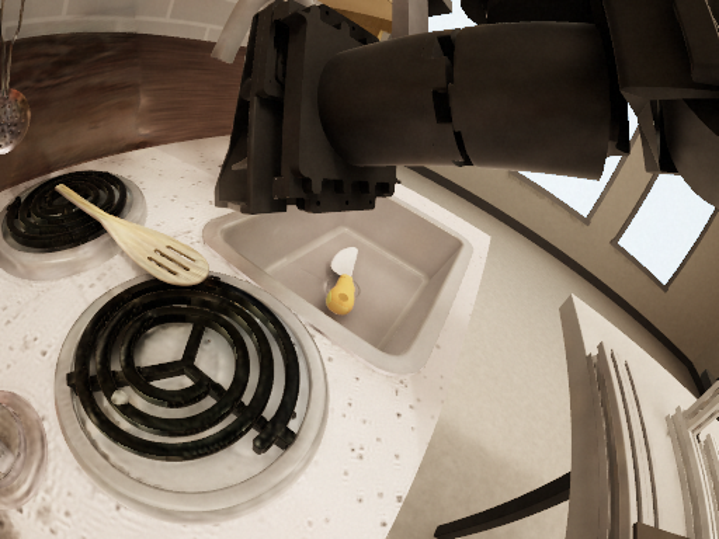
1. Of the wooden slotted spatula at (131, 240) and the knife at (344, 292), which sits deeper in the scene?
The knife
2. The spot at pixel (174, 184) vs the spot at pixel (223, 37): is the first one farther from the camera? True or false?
True
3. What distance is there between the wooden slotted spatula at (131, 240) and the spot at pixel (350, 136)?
Approx. 5.3 inches
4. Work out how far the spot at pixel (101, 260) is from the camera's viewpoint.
Approx. 5.7 inches
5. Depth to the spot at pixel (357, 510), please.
Approx. 4.0 inches
